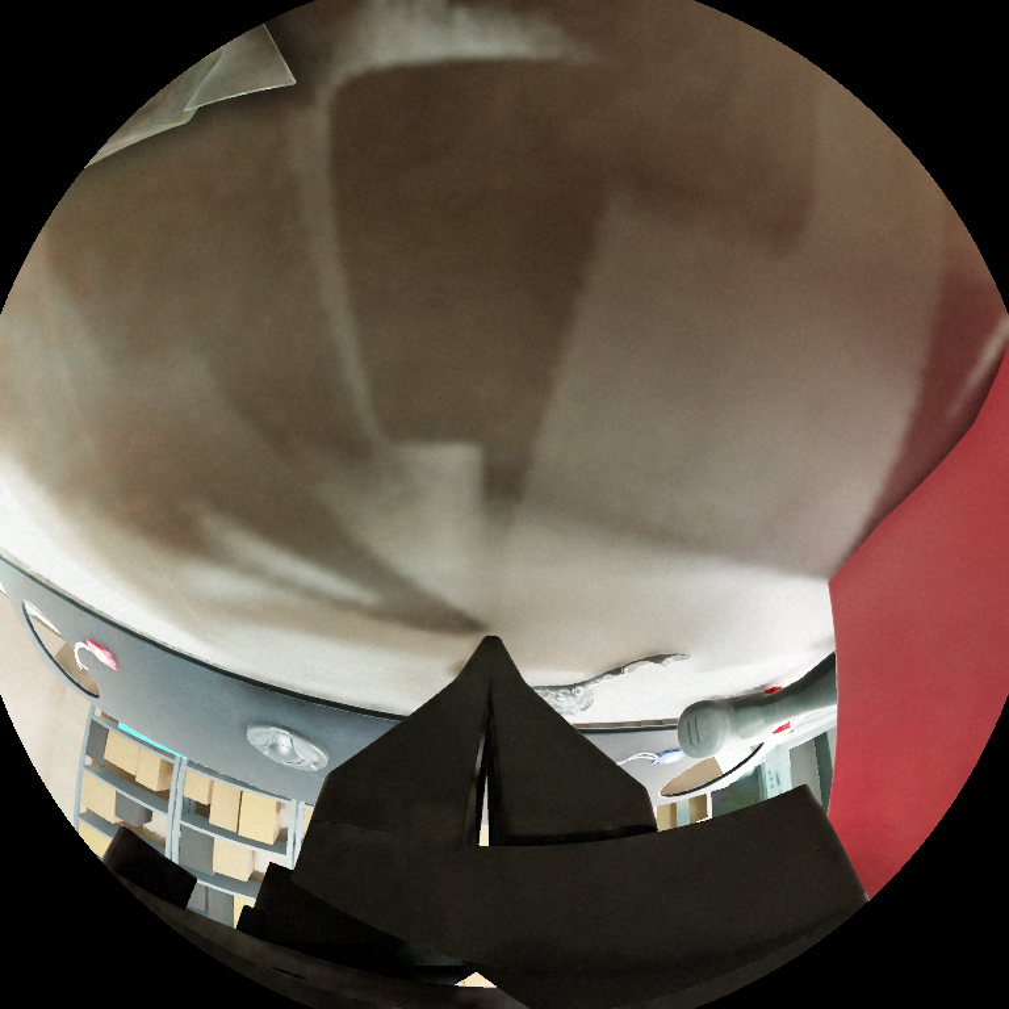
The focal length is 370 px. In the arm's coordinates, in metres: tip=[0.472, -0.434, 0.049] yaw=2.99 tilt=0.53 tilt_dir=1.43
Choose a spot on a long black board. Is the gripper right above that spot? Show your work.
Long black board: pixel (174, 704)
Going straight down, the gripper lands at: (492, 636)
Error right in the image ≈ -0.335 m
Error up in the image ≈ -0.223 m
Image right, in the arm's axes = (cos(yaw), sin(yaw)) = (cos(2.99), sin(2.99)) = (-0.989, 0.151)
Image up, in the arm's axes = (-sin(yaw), cos(yaw)) = (-0.151, -0.989)
Move = error right * image right + error up * image up = -0.335 * (-0.989, 0.151) + (-0.223) * (-0.151, -0.989) = (0.365, 0.170) m
Goal = tip + move = (0.472, -0.434) + (0.365, 0.170) = (0.837, -0.264) m
Distance to move = sqrt(0.365^2 + 0.170^2) = 0.403 m
Lined up (within 0.02 m)? 0.403 >= 0.02, so no
